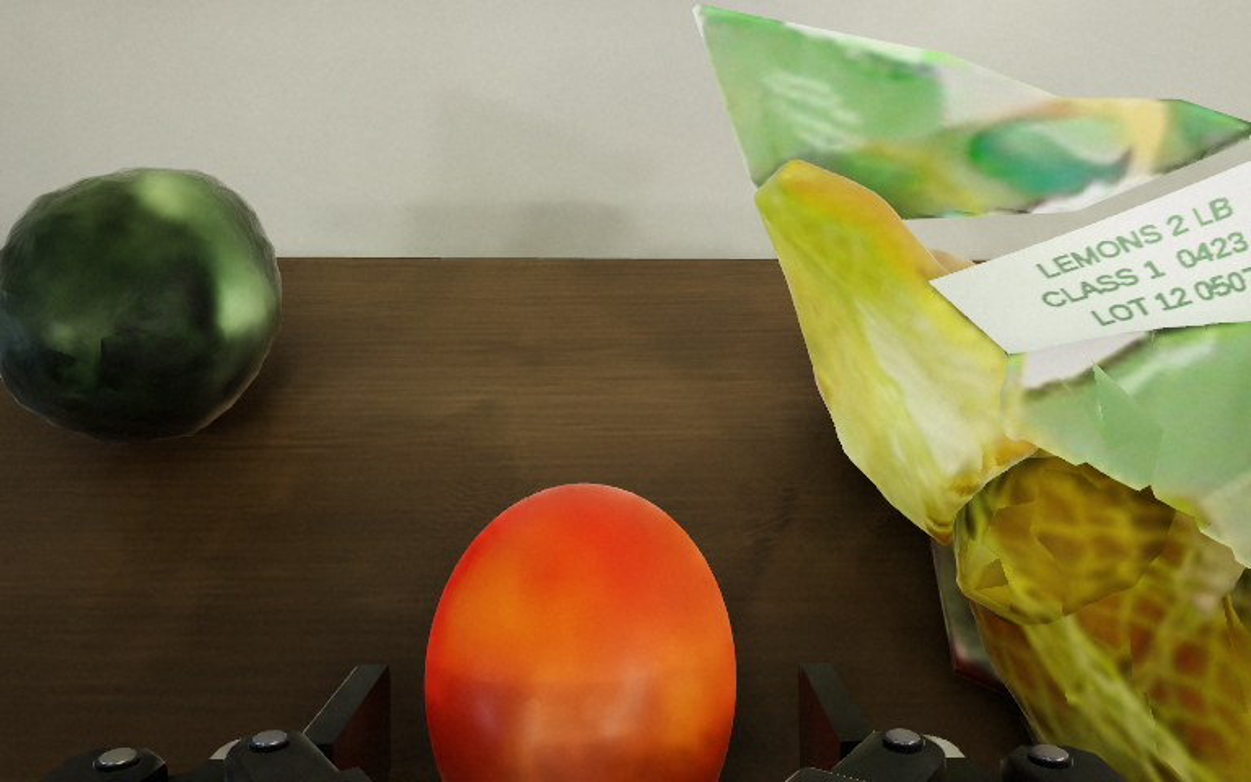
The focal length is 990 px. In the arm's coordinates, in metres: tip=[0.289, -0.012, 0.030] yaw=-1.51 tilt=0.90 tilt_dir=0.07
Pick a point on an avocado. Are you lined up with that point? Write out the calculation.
Avocado: pixel (106, 289)
Going straight down, the gripper lands at: (597, 720)
Gap right in the image ≈ -0.109 m
Gap up in the image ≈ 0.072 m
Image right, in the arm's axes = (cos(yaw), sin(yaw)) = (cos(-1.51), sin(-1.51)) = (0.061, -0.998)
Image up, in the arm's axes = (-sin(yaw), cos(yaw)) = (0.998, 0.061)
Move = gap right × image right + gap up × image up = -0.109 × (0.061, -0.998) + 0.072 × (0.998, 0.061) = (0.065, 0.113) m
Target = tip + move = (0.289, -0.012) + (0.065, 0.113) = (0.354, 0.101) m
Length of the move = √(0.065² + 0.113²) = 0.130 m
Lined up (within 0.02 m)? 0.130 ≥ 0.02, so no
